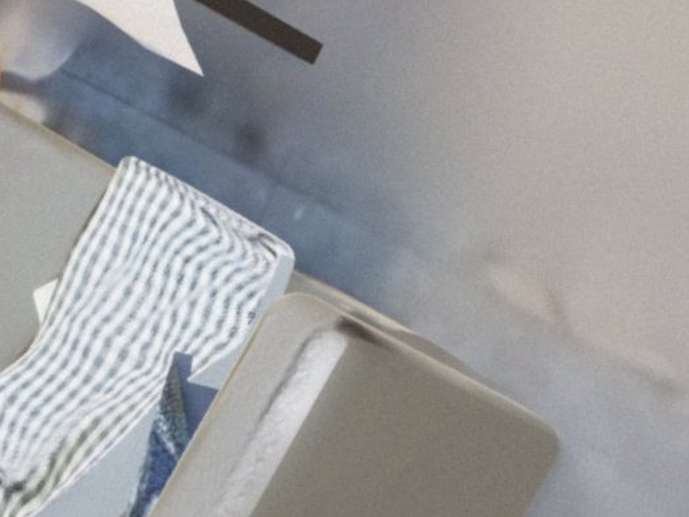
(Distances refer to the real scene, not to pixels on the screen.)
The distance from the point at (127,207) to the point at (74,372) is 19 cm.
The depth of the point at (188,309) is 163 cm.
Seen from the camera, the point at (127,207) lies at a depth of 173 cm.
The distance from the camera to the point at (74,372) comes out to 167 cm.
